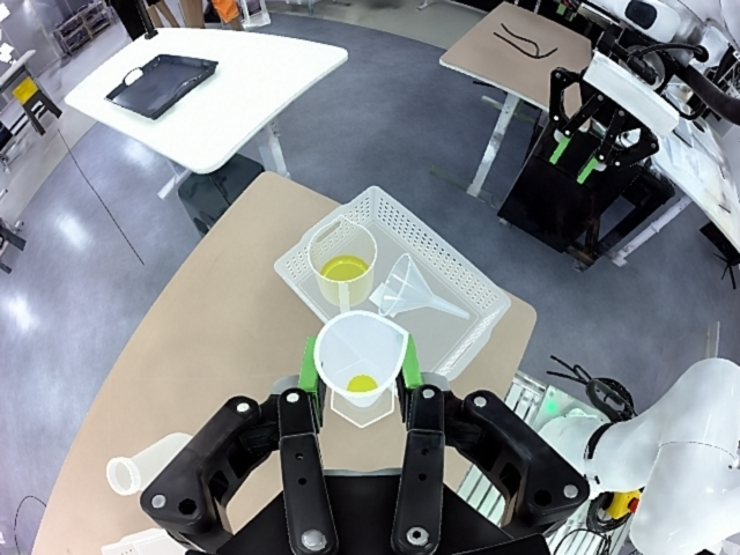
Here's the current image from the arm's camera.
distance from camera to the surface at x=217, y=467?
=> Approximately 8.8 cm.
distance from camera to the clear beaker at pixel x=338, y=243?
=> Approximately 49.0 cm.
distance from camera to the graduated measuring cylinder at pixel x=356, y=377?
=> Approximately 30.4 cm.
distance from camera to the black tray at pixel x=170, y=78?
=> Approximately 82.1 cm.
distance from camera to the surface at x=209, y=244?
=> Approximately 55.7 cm.
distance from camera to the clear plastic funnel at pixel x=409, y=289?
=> Approximately 44.1 cm.
